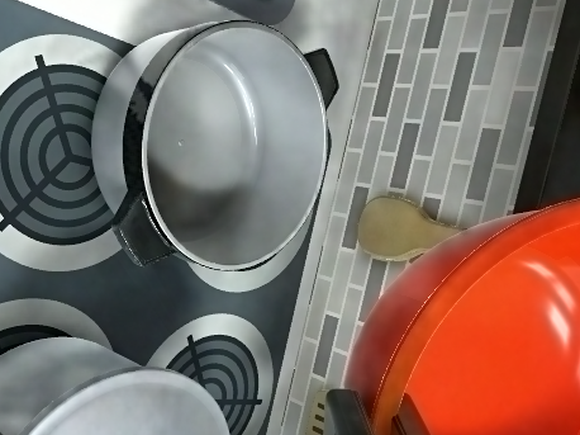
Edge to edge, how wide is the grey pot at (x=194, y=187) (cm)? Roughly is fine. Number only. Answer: 13
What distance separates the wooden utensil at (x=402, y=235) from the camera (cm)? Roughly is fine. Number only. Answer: 44
